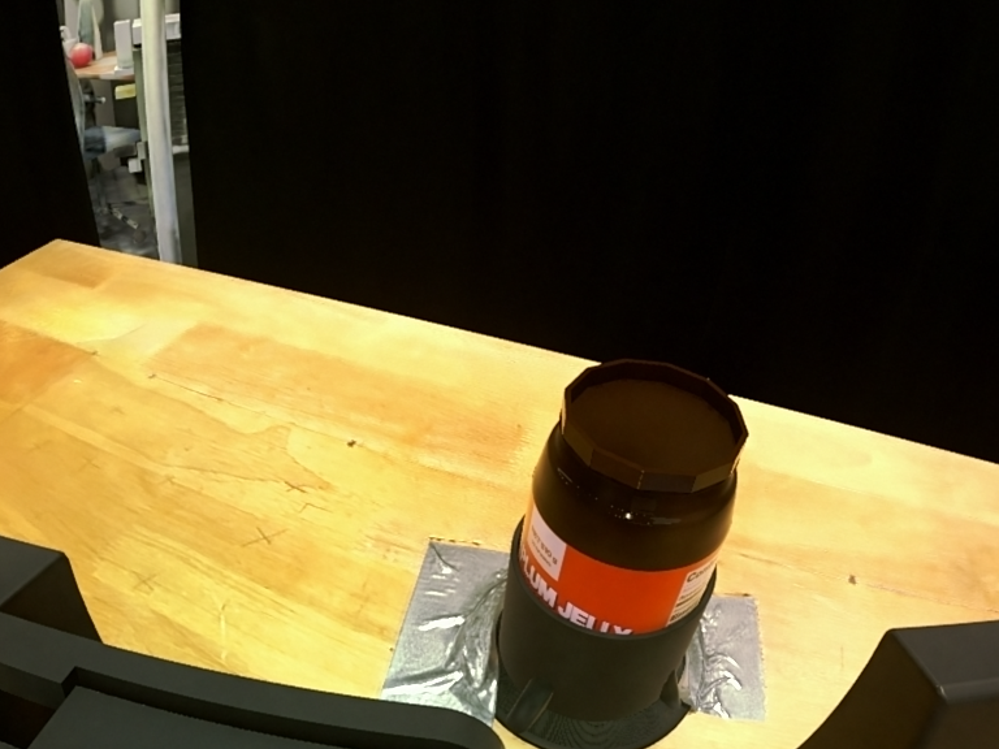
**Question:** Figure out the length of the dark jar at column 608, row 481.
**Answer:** ~94 millimetres

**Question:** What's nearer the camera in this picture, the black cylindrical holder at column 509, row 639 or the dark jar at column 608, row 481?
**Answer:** The dark jar

